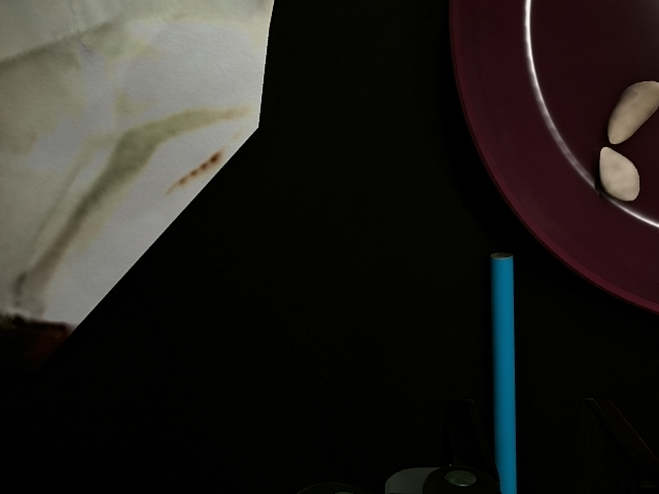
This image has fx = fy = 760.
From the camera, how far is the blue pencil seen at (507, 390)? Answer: 24.9 cm.
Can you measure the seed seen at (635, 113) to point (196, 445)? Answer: 18.1 cm.
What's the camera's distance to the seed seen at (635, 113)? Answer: 22.5 cm.
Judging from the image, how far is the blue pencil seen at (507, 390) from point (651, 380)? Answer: 5.1 cm.
